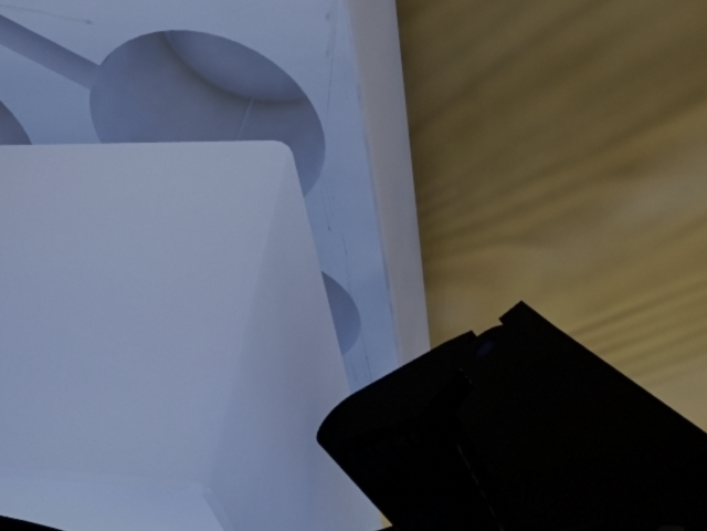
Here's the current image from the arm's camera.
Input: How far back from the lens is the spot at pixel [378, 236]? (Unit: cm) Digits only.
Output: 20.7
Input: Taking 4.9 centimeters as the threshold, is the spot at pixel [612, 396] beyond it from the camera? True or false?
Output: True.
Input: Which is farther from the spot the photo was taken from, the spot at pixel [200, 39] or the spot at pixel [230, 232]?
Output: spot at pixel [200, 39]
Input: What's the as-the-crow-flies distance from the spot at pixel [612, 396] to the spot at pixel [230, 232]? (Unit: cm) Digits only.
Output: 5.3
Input: please estimate depth for the spot at pixel [697, 374]
(Unit: cm) Digits only.
Output: 32.4
Input: The spot at pixel [378, 236] is how far from the spot at pixel [200, 39]? (Unit: cm) Digits only.
Output: 7.9
